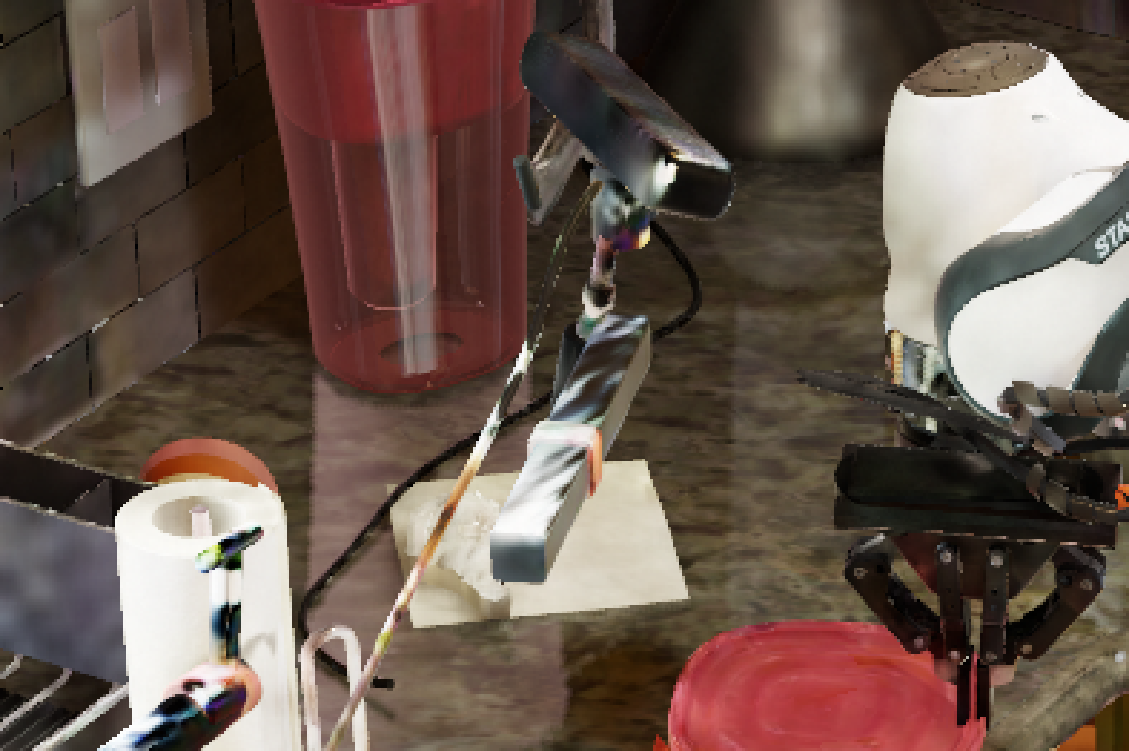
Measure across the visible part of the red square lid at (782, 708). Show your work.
Physical size: about 15.8 cm
Opposite edges: (671, 702), (985, 721)
Size in pixels = sqrt((985 - 671)^2 + (721 - 702)^2) = 315 px
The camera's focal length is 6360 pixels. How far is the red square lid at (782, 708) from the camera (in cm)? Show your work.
Depth = focal length * physical size / size in pixels = 6360 * 15.8 / 315 = 319.0 cm
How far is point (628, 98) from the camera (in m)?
2.897
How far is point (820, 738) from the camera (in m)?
3.133
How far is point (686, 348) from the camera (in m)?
3.618
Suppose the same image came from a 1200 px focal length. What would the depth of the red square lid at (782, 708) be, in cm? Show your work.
Depth = focal length * physical size / size in pixels = 1200 * 15.8 / 315 = 60.2 cm
